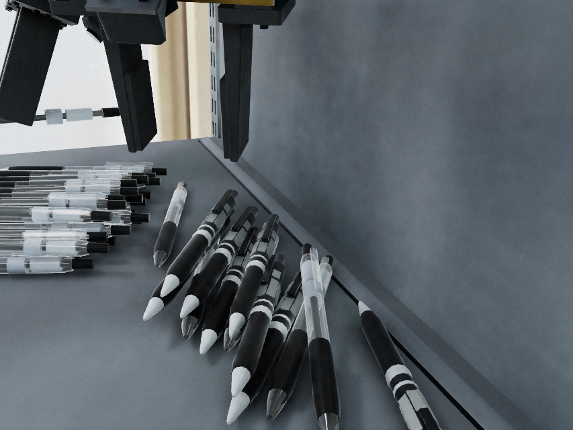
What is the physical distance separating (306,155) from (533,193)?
21.8 centimetres

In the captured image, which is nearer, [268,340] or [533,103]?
[533,103]

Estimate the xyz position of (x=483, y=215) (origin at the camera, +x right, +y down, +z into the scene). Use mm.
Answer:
(88, 0, 257)

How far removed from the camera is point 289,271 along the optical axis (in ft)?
1.180

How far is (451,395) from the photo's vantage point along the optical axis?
258 mm

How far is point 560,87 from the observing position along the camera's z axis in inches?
8.28

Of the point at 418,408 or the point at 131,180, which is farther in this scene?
the point at 131,180

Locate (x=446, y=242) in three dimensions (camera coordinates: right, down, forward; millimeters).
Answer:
(79, 13, 284)

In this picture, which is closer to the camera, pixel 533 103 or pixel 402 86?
pixel 533 103

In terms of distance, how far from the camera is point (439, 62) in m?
0.272

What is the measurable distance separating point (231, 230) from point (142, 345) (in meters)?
0.106

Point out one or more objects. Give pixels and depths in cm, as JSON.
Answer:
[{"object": "black pen", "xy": [252, 335], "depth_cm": 26.1}]

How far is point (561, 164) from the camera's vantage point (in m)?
0.214

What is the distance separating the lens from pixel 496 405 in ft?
0.830

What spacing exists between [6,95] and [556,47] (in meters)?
0.312

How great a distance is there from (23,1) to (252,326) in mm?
232

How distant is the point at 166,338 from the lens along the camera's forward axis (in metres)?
0.290

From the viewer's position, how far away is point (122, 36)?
0.720 ft
